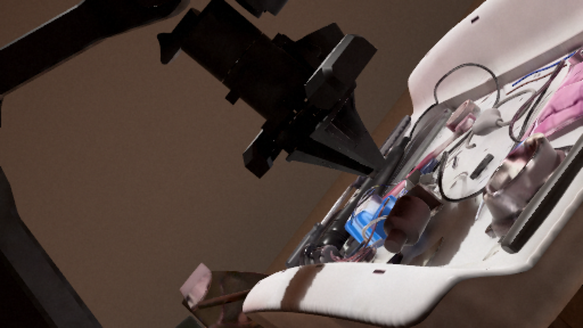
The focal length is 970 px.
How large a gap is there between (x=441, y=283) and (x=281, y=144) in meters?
0.34

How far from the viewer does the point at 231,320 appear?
99.08 inches

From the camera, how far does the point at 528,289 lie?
558 millimetres

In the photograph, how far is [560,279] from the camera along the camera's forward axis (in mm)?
562

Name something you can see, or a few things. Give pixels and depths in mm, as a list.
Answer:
- black cord (518,141): 744 mm

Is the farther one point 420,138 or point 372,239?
point 420,138

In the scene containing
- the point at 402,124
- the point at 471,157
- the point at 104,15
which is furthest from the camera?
the point at 402,124

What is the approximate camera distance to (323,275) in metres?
0.77

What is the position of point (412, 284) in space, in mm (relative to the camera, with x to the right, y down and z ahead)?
(74, 73, 590)

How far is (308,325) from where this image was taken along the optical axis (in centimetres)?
85.0

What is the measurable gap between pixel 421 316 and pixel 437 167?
48.4 cm

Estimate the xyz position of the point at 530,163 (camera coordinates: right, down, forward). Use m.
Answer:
(0.161, 0.000, 0.652)

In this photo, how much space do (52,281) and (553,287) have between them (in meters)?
0.29

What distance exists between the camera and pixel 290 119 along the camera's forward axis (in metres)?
0.87

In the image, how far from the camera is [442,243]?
808mm

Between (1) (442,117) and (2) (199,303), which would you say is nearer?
(1) (442,117)

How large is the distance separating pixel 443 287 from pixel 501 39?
1.689 ft

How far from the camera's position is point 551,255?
0.56m
